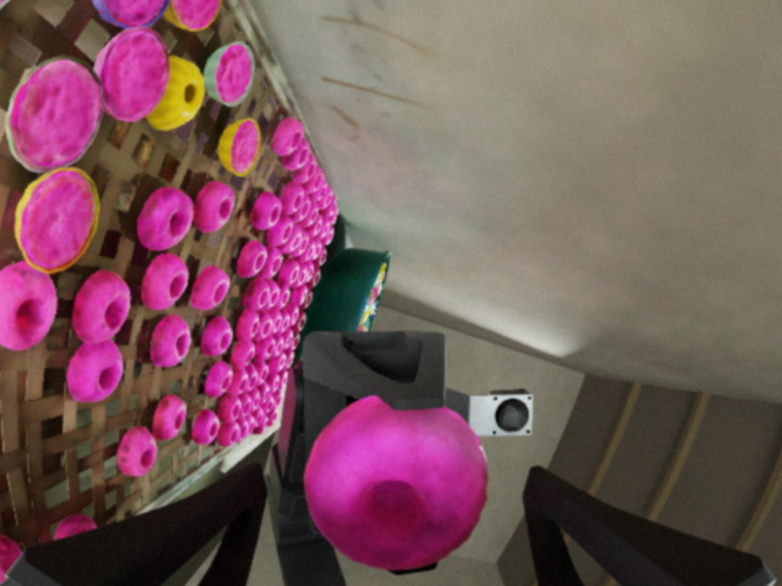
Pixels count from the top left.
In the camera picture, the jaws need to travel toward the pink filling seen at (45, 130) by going up.
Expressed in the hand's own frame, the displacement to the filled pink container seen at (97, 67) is 0.17 m left, 0.18 m up and 0.08 m forward.
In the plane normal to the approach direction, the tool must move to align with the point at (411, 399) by 0.00 m right and 0.03 m up.
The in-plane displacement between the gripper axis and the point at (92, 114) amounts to 0.17 m left and 0.15 m up.
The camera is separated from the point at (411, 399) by 0.10 m.
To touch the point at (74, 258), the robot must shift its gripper 0.21 m left, 0.06 m up and 0.09 m forward.
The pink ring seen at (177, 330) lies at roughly 0.34 m from the camera.
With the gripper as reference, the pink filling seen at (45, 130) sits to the left.
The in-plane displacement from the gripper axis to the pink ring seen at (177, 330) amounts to 0.22 m left and 0.04 m down.
